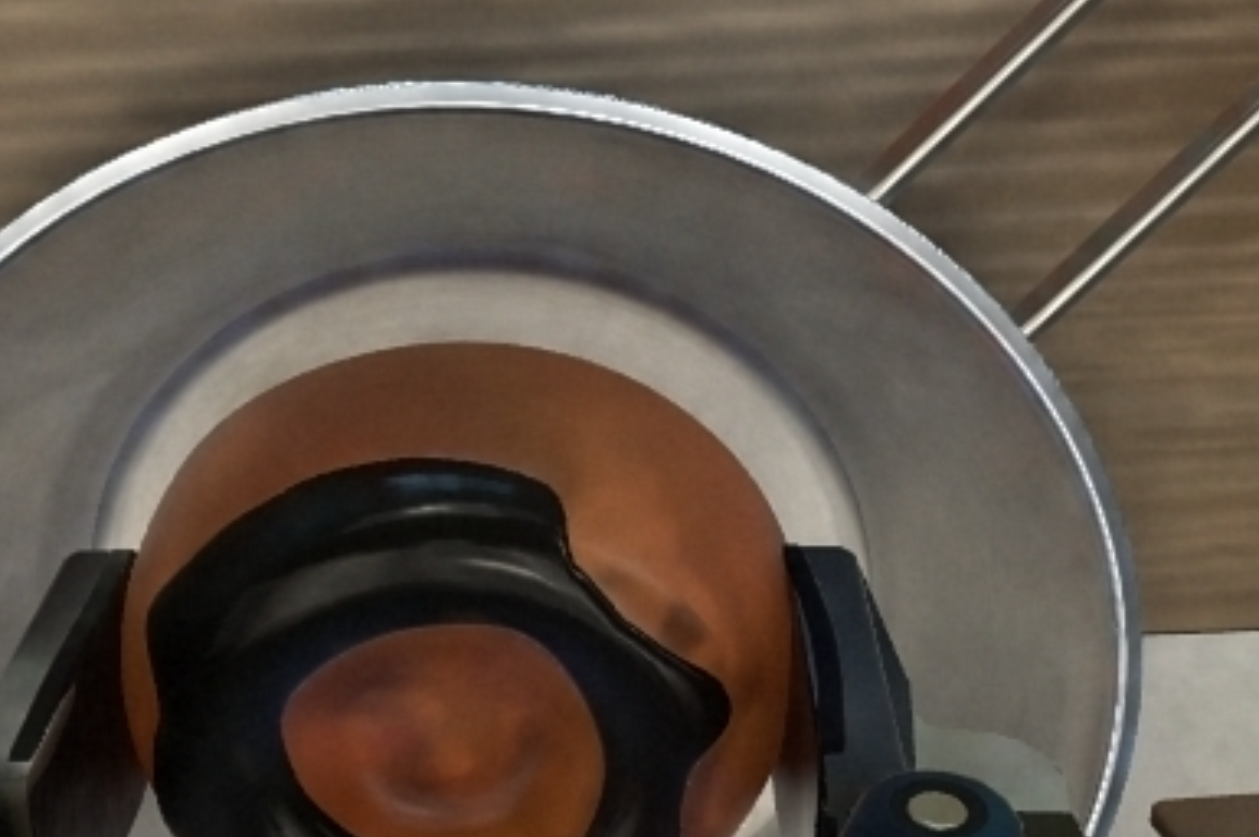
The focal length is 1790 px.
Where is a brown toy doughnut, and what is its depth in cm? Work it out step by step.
Pixel: (472, 747)
Edge pixels: (120, 657), (791, 657)
Size in the image = 791 - 120 = 671 px
Physical size ≈ 5.7 cm
Depth = focal length * physical size / size in the image = 1790 * 5.7 / 671 = 15.2 cm
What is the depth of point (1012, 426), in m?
0.17
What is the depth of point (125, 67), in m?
0.18
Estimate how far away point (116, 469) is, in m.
0.20
